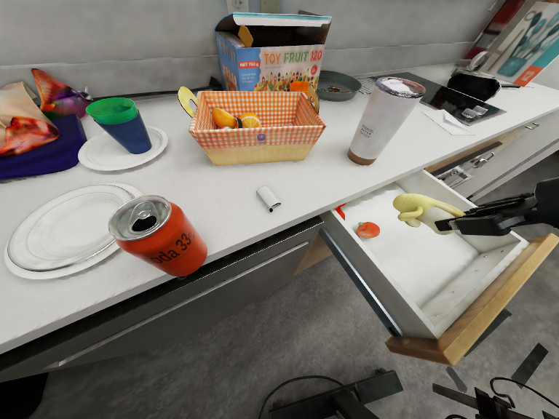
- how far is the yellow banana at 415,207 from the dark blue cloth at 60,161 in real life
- 30.2 inches
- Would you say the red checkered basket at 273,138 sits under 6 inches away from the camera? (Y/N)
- N
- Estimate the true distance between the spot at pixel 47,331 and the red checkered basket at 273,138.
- 17.4 inches
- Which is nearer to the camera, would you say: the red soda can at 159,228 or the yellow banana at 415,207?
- The red soda can
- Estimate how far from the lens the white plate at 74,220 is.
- 11.0 inches
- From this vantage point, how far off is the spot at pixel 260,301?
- 39.0 inches
